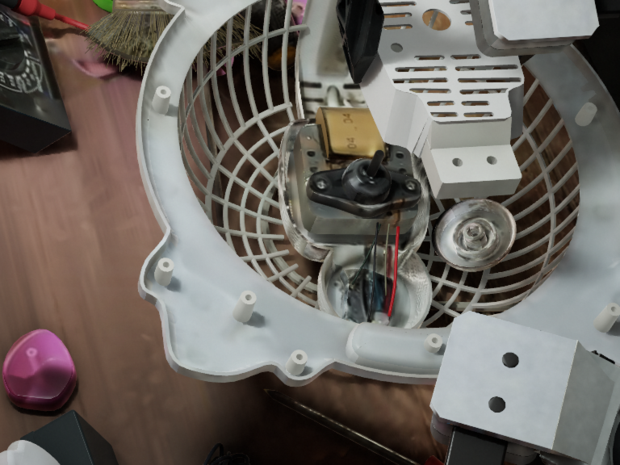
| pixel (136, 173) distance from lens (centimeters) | 94.0 |
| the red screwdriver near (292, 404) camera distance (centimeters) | 85.9 |
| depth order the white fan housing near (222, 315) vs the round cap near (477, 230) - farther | round cap |
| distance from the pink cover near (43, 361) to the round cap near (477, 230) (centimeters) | 24.1 |
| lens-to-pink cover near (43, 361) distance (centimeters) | 86.2 |
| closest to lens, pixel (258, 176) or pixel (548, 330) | pixel (548, 330) |
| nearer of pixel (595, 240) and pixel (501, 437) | pixel (501, 437) |
